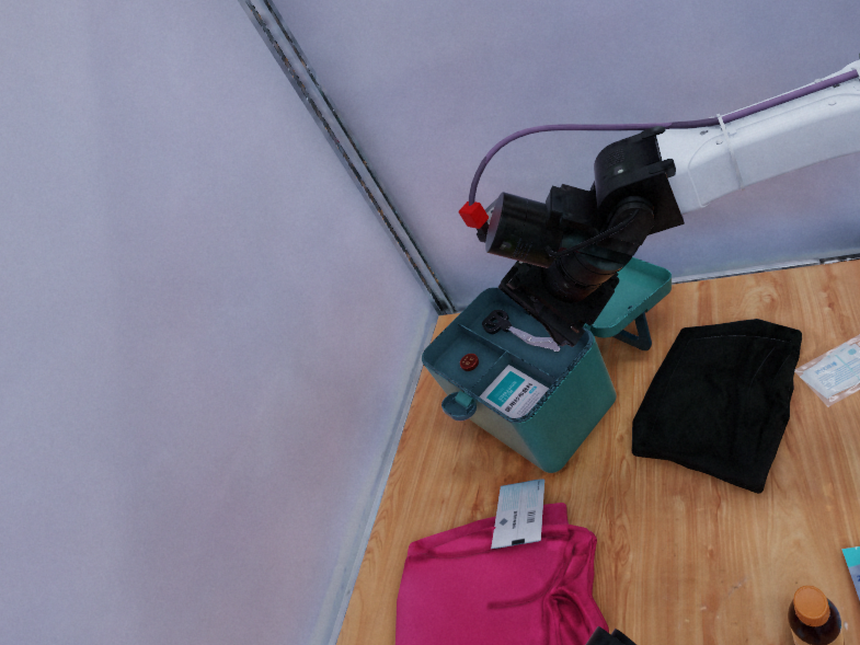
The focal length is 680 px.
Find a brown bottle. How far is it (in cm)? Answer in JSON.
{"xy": [807, 640], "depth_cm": 60.4}
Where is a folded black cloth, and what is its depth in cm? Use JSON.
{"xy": [734, 421], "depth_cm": 83.2}
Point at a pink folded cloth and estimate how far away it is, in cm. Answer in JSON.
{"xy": [474, 628], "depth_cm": 75.2}
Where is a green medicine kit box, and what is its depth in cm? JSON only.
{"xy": [577, 416], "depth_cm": 87.6}
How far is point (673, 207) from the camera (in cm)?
55.5
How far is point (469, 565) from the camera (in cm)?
81.0
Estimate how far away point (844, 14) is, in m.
0.805
